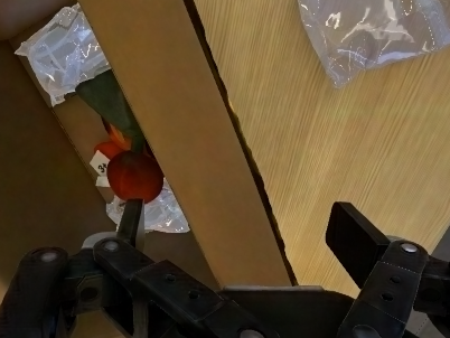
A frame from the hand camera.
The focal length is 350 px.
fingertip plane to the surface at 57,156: 33.8 centimeters.
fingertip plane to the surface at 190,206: 8.7 centimeters.
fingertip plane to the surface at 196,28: 2.7 centimeters.
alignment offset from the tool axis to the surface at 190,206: Left 1.7 centimeters; down 4.3 centimeters.
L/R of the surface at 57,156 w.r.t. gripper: Left.
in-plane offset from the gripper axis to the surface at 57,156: Left 19.7 centimeters; down 8.3 centimeters.
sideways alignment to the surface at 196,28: Left 1.7 centimeters.
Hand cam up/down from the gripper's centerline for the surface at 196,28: Up.
